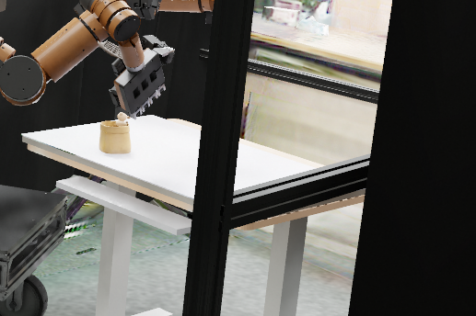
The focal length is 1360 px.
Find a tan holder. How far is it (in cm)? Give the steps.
Position in the image: (120, 144)
Edge pixels: (99, 133), (129, 133)
Size in the image = 129 - 99 = 30 px
True size ≈ 7.7 cm
Distance = focal length · true size / size in the image = 1360 · 7.7 / 30 = 349.1 cm
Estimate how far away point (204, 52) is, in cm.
478.7
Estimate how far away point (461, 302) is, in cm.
226.3
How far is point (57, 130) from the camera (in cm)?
370.1
